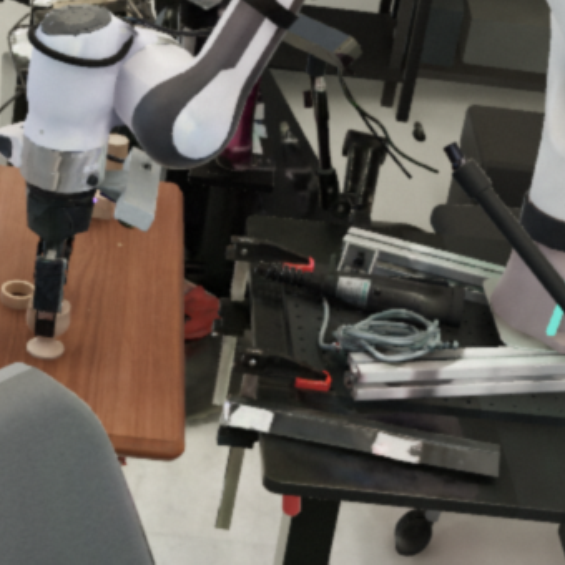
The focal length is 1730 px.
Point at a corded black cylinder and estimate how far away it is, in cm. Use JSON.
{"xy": [379, 296], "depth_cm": 204.4}
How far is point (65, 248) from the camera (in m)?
1.813
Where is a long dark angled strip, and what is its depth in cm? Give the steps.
Position in the image: (283, 421)
Endpoints: (224, 409), (499, 461)
Size in pixels = sqrt((499 - 224)**2 + (461 - 409)**2) = 280 px
True size ~ 29.0 cm
Depth = focal length * true size / size in pixels = 1730 * 29.0 / 280 = 179.2 cm
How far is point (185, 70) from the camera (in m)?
1.666
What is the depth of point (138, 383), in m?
1.848
